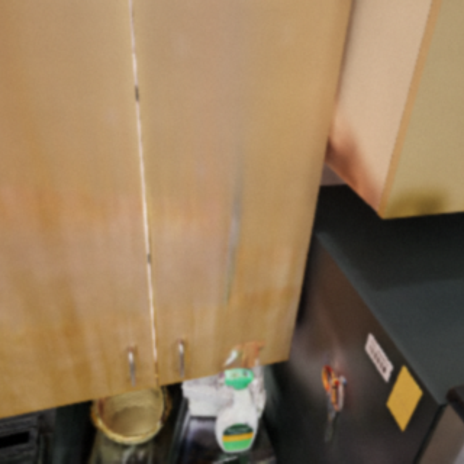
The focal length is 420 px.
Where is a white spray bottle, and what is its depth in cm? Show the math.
Pixel: (237, 424)
Endpoints: (220, 410), (256, 410)
Size in the image = 256 - 220 = 36 px
Real size ≈ 9.1 cm
Distance from the camera = focal length · real size / size in the image = 420 · 9.1 / 36 = 106.2 cm
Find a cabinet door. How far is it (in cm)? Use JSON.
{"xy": [224, 108], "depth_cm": 70.7}
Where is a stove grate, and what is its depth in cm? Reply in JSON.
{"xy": [18, 448], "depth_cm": 125.6}
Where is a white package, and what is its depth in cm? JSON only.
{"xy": [212, 411], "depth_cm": 115.9}
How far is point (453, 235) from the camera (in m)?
0.991
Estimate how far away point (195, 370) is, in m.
1.031
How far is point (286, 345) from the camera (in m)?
1.091
